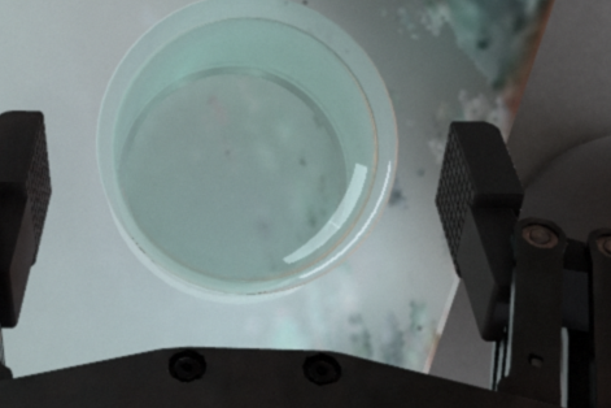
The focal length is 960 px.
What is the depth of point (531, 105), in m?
0.643
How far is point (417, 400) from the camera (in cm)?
11.1
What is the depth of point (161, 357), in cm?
11.6
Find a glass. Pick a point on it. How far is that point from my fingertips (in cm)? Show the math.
Where the fingertips would meet: pixel (244, 164), depth ≈ 16.5 cm
Glass: pixel (244, 114), depth ≈ 16.3 cm
Ahead = object depth - fingertip depth = 16.3 - 16.5 = -0.2 cm
Right of the fingertips ≈ 0.0 cm
Down from the fingertips ≈ -0.8 cm
Distance = sqrt(ahead^2 + right^2 + down^2) = sqrt((-0.2)^2 + 0.0^2 + (-0.8)^2) = 0.8 cm
